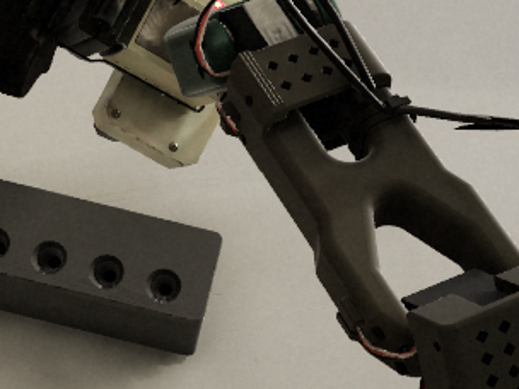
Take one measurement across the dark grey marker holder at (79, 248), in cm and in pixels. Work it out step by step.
Physical size ≈ 5.8 cm
Edge pixels: (35, 319), (66, 194)
Size in the image = √((66 − 35)² + (319 − 194)²) = 129 px
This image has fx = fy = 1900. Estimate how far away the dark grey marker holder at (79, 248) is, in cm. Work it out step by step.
Distance from the camera = focal length × physical size ÷ size in the image = 1900 × 5.8 ÷ 129 = 85.4 cm
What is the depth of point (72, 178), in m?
0.91
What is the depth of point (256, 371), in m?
0.87
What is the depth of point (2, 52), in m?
0.78
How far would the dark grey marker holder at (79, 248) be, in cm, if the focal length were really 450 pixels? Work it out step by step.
Distance from the camera = focal length × physical size ÷ size in the image = 450 × 5.8 ÷ 129 = 20.2 cm
